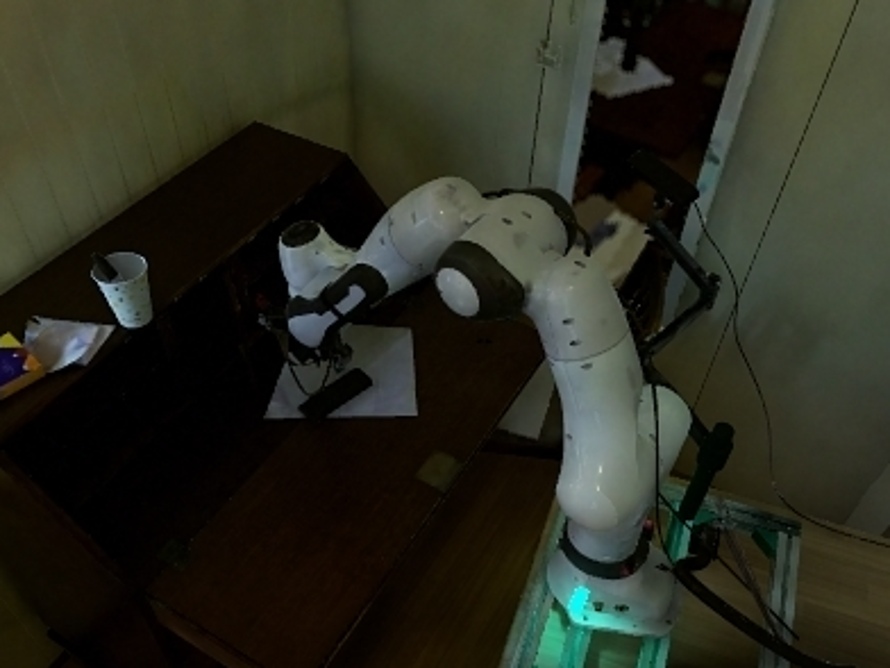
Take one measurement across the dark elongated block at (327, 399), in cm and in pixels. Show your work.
Real span: about 15.5 cm
Edge pixels: (305, 415), (365, 374)
Span in pixels = sqrt((365 - 305)^2 + (415 - 374)^2) = 73 px
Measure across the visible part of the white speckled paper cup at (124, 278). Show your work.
Real span: about 12.9 cm
Edge pixels: (110, 254), (149, 320)
Span in pixels = sqrt((149 - 110)^2 + (320 - 254)^2) = 77 px
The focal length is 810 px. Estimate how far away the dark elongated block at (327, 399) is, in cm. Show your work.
Distance = focal length * real span / span in pixels = 810 * 15.5 / 73 = 172.0 cm
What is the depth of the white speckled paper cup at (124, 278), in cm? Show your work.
Distance = focal length * real span / span in pixels = 810 * 12.9 / 77 = 135.7 cm
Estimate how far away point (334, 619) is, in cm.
137.0
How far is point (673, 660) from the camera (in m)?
1.322
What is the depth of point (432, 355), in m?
1.781
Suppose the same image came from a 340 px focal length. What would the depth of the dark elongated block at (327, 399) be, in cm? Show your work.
Distance = focal length * real span / span in pixels = 340 * 15.5 / 73 = 72.2 cm
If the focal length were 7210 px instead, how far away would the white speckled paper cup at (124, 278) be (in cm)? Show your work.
Distance = focal length * real span / span in pixels = 7210 * 12.9 / 77 = 1207.9 cm
